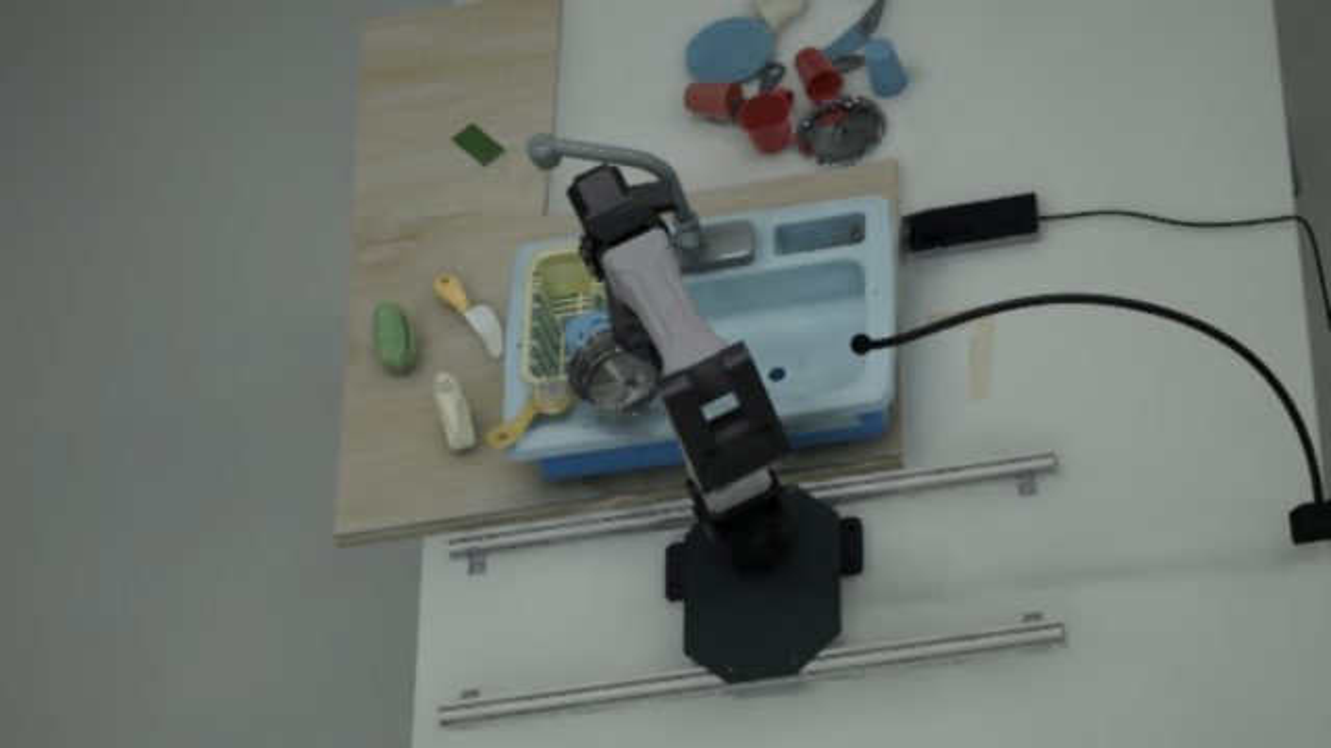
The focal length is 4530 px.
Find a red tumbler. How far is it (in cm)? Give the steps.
Location: (716, 102)
Endpoints: (684, 89), (738, 103)
Span in the image = sqrt((738 - 684)**2 + (103 - 89)**2) = 56 px
Real span ~ 6.0 cm
Distance from the camera = focal length * real span / span in the image = 4530 * 6.0 / 56 = 485.4 cm
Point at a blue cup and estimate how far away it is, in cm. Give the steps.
Location: (876, 52)
Endpoints: (874, 39), (893, 95)
Span in the image = sqrt((893 - 874)**2 + (95 - 39)**2) = 59 px
Real span ~ 6.4 cm
Distance from the camera = focal length * real span / span in the image = 4530 * 6.4 / 59 = 491.4 cm
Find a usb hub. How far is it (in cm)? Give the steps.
Location: (947, 225)
Endpoints: (902, 238), (1037, 216)
Span in the image = sqrt((1037 - 902)**2 + (238 - 216)**2) = 137 px
Real span ~ 14.1 cm
Distance from the camera = focal length * real span / span in the image = 4530 * 14.1 / 137 = 466.2 cm
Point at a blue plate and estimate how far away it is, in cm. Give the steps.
Location: (703, 57)
Endpoints: (686, 49), (773, 49)
Span in the image = 773 - 686 = 87 px
Real span ~ 9.8 cm
Distance from the camera = focal length * real span / span in the image = 4530 * 9.8 / 87 = 510.3 cm
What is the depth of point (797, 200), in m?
4.760
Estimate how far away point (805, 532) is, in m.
4.458
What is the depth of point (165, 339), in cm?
591.6
